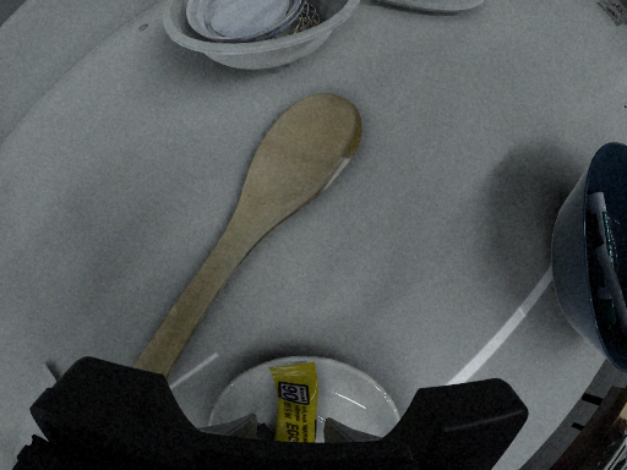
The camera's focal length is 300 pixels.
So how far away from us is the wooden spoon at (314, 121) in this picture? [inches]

7.8 inches.

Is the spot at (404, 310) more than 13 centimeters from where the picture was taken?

Yes.

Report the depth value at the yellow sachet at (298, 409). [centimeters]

15.6 centimeters.

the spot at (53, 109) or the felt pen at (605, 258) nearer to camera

The felt pen at (605, 258).

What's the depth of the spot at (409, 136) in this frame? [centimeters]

20.5 centimeters.

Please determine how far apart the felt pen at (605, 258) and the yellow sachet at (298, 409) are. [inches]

10.3 inches.

